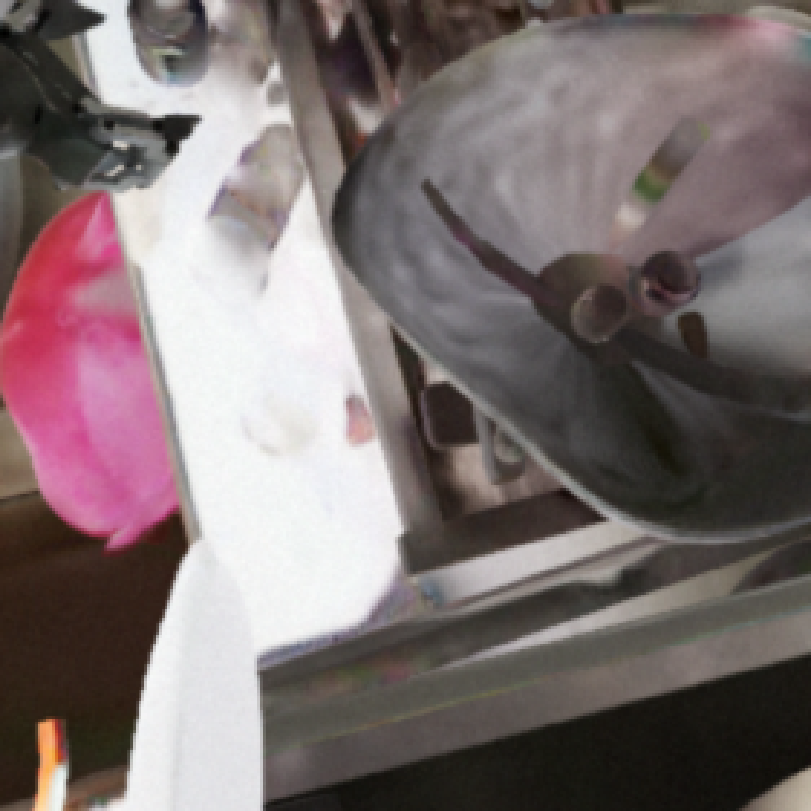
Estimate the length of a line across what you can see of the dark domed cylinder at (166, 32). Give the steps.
True size ≈ 4.6 cm
Opposite edges: (132, 40), (207, 23)
Apparent size = √((207 − 132)² + (40 − 23)²) = 77 px
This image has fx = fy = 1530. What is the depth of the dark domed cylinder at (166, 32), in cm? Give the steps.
Depth = focal length × true size / apparent size = 1530 × 4.6 / 77 = 91.4 cm
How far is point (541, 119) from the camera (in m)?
0.809
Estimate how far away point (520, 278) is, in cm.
84.6
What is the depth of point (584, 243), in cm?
85.9
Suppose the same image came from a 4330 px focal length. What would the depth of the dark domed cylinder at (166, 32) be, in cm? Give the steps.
Depth = focal length × true size / apparent size = 4330 × 4.6 / 77 = 258.7 cm
